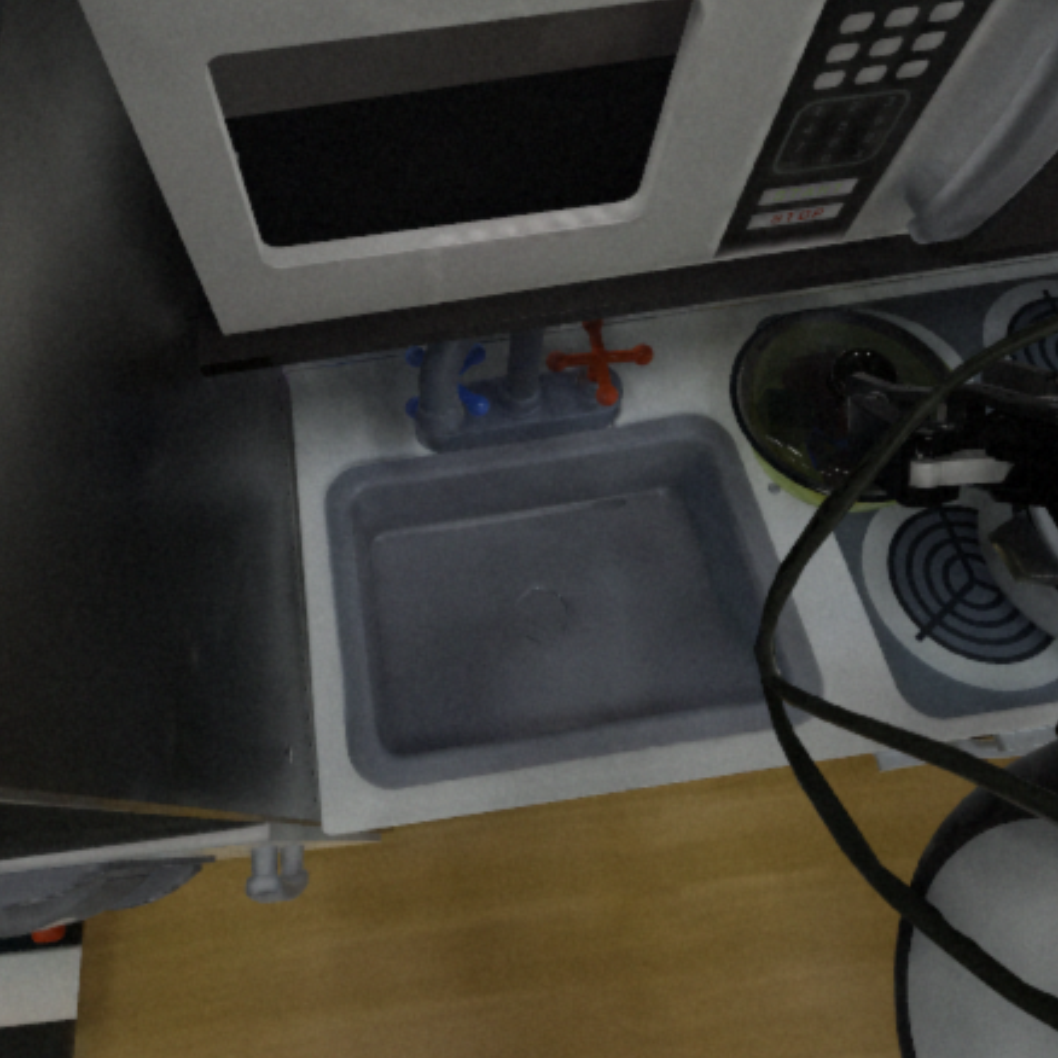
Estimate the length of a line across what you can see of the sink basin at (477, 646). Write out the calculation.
True size ≈ 18.3 cm
Opposite edges: (529, 439), (579, 757)
Size in pixels = √((579 − 529)² + (757 − 439)²) = 322 px
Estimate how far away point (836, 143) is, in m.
0.26
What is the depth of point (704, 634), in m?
0.51
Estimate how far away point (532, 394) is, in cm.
47.4
